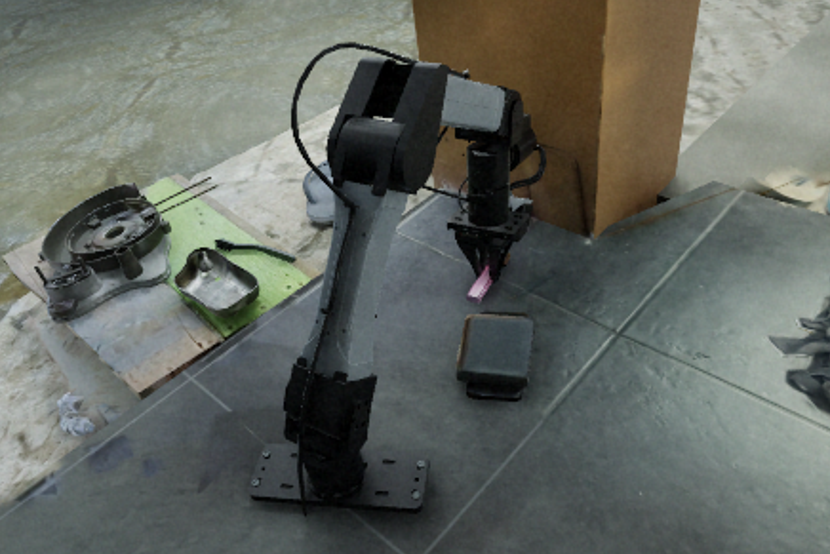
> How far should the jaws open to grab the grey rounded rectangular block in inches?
3.5in
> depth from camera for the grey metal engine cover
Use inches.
45.0in
